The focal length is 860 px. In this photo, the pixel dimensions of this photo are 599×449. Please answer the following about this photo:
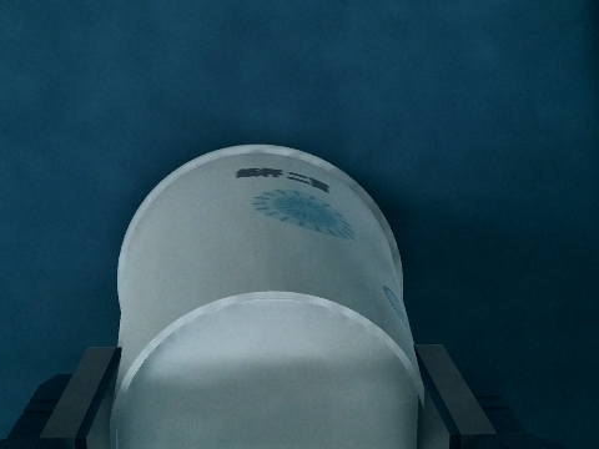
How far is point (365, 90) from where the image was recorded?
0.21 meters

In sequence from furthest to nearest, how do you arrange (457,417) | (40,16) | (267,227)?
1. (40,16)
2. (267,227)
3. (457,417)

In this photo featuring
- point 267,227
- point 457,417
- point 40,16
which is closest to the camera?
point 457,417

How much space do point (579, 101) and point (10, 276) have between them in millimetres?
149

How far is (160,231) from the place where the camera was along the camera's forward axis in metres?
0.18

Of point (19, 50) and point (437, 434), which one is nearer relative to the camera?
point (437, 434)

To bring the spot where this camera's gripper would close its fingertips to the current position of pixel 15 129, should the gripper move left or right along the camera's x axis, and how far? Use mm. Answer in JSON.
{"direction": "left", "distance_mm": 63}

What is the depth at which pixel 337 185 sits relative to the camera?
0.20 meters

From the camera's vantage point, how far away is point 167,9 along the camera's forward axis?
0.20 meters

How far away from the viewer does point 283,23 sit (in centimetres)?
20.6

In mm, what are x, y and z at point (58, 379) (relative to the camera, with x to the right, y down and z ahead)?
(-41, 27, 146)

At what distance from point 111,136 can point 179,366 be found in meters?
0.09

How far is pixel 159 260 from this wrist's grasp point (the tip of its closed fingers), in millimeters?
35

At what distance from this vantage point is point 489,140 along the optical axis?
0.22m

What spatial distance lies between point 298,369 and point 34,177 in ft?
0.34

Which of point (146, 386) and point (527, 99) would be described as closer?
point (146, 386)

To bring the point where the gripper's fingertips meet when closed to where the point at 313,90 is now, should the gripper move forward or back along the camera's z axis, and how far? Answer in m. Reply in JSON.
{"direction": "forward", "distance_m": 0.056}

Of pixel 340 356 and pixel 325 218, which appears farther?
pixel 325 218

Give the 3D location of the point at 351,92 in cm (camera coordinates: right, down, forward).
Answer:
(1.3, -3.2, 21.1)

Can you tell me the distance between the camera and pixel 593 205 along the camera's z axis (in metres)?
0.22

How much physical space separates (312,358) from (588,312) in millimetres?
115

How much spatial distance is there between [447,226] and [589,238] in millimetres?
37

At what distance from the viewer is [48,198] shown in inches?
8.33

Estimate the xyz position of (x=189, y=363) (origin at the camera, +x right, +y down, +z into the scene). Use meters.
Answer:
(-0.018, 0.022, 0.137)

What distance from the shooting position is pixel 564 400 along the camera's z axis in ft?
0.77

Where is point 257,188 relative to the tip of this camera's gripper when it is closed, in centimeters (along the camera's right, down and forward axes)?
(-0.3, -4.0, 2.8)

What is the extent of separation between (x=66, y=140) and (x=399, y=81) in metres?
0.08
